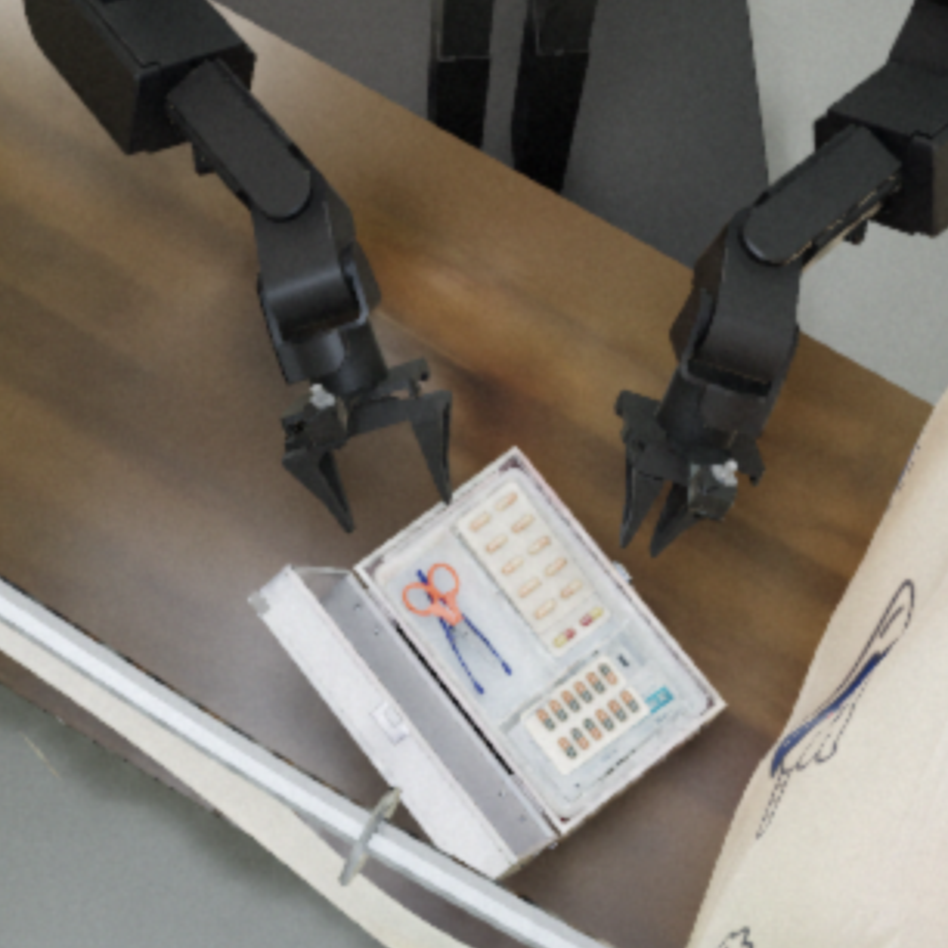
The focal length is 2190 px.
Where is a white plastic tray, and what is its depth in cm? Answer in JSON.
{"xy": [487, 605], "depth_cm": 169.9}
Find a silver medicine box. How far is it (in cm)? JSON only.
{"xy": [410, 698], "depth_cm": 164.0}
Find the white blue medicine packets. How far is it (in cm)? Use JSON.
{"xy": [645, 686], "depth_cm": 167.2}
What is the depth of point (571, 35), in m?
2.045
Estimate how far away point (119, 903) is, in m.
2.440
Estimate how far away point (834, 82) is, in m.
2.714
